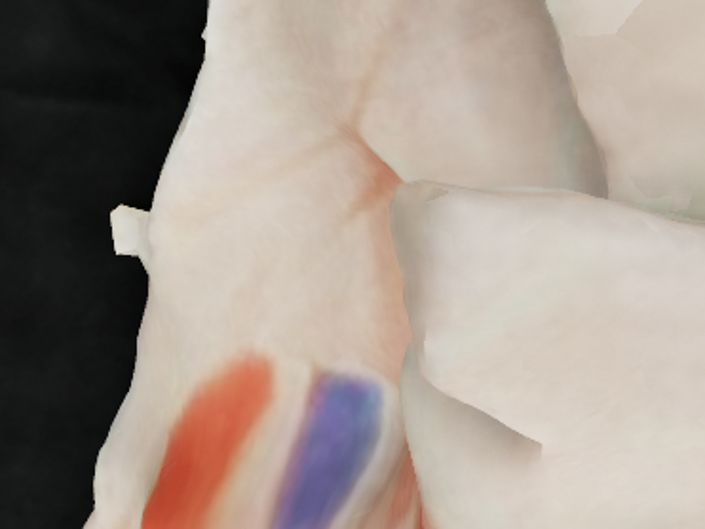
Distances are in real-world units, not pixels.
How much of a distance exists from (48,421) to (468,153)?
0.090 meters

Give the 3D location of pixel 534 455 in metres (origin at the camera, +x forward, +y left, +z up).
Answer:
(0.212, -0.021, -0.022)

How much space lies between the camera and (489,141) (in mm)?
237

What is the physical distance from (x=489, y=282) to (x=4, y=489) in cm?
12.6

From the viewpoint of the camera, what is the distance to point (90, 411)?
28.8cm

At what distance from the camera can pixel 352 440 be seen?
0.260 m

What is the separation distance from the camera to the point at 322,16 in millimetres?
236

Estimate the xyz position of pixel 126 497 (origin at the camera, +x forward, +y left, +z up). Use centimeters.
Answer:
(27.0, 3.4, -3.5)

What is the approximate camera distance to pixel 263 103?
249 millimetres

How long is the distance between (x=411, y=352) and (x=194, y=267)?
0.172 feet

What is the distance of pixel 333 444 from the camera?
0.259 m

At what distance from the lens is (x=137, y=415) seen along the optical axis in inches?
10.78

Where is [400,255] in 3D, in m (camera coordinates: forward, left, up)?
(0.195, -0.005, 0.001)

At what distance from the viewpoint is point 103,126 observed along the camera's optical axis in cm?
27.3

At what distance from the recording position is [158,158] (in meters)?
0.275
